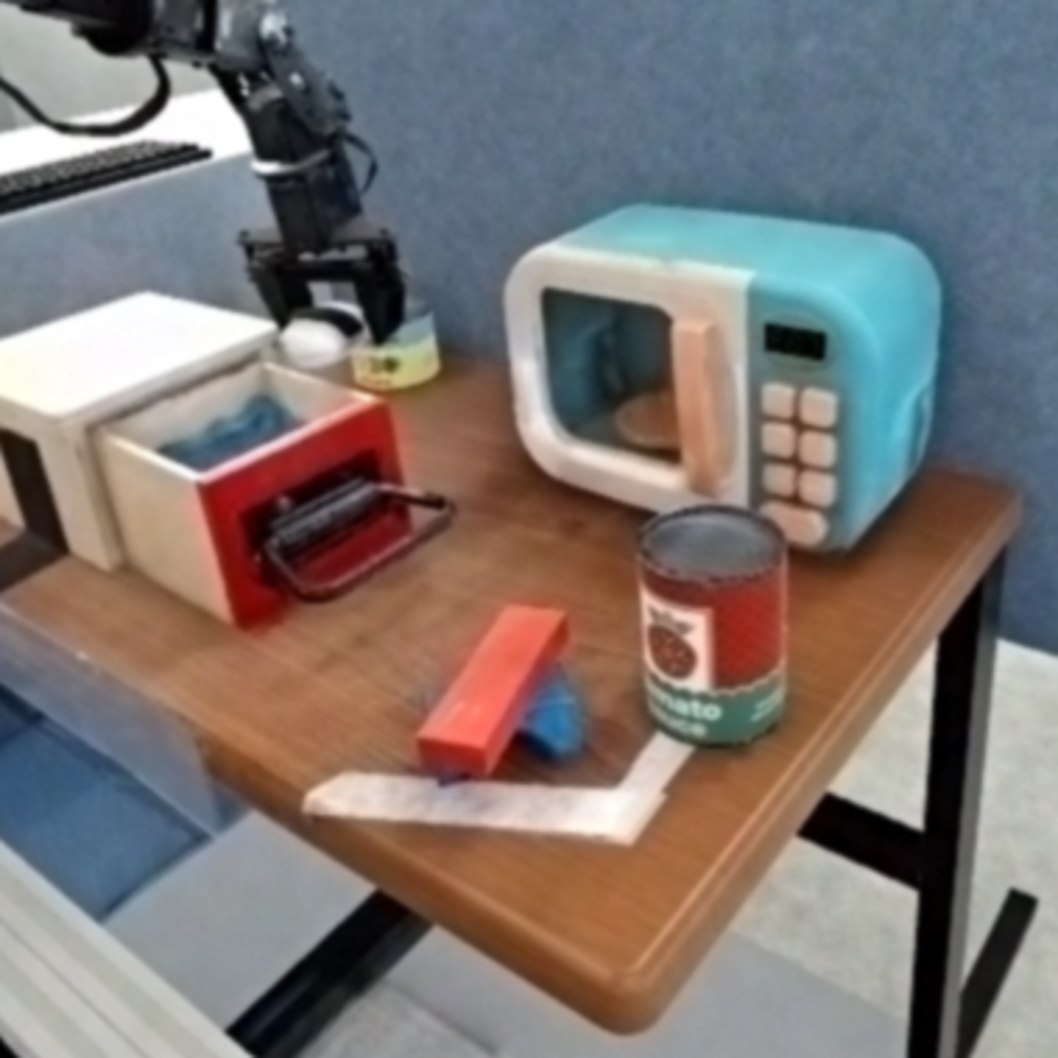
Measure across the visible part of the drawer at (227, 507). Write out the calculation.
Real size ~ 16.5 cm
Endpoints: (120, 549), (396, 441)
Apparent size = sqrt((396 - 120)**2 + (549 - 441)**2) = 296 px
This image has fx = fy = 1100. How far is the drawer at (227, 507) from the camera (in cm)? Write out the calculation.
Distance from the camera = focal length * real size / apparent size = 1100 * 16.5 / 296 = 61.3 cm
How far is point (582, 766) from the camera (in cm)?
45.0
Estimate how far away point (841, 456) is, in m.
0.535
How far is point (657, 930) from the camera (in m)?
0.376
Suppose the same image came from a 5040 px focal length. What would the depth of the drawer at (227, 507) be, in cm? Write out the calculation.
Distance from the camera = focal length * real size / apparent size = 5040 * 16.5 / 296 = 280.9 cm
